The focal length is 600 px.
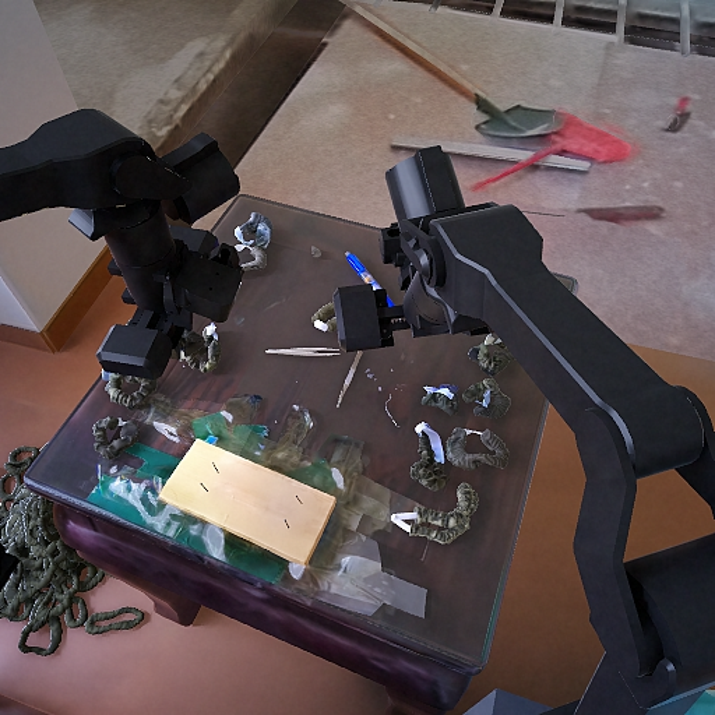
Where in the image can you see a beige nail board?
[215,485]

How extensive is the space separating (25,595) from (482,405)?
3.357ft

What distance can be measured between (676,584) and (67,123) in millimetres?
499

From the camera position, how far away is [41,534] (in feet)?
3.92

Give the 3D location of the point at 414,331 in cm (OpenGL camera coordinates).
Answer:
(5.3, 2.4, -56.7)

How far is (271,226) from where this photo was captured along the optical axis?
950 mm

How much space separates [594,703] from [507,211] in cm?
31.6

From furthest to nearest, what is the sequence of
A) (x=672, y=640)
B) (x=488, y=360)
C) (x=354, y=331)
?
(x=488, y=360) > (x=354, y=331) > (x=672, y=640)

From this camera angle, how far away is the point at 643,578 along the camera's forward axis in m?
0.27

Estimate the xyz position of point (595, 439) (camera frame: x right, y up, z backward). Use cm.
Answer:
(11.1, -3.8, -28.2)

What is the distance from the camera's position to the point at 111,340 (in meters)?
0.57

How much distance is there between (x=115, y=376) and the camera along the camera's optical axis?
0.77m

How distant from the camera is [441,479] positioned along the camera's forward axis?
0.69m

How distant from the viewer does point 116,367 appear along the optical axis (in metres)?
0.57

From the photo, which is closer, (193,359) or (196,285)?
(196,285)

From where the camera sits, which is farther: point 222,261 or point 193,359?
point 193,359

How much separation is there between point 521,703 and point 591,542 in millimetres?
391

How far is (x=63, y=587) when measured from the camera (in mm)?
1214

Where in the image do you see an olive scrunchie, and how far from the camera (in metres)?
(465, 507), 0.674 metres
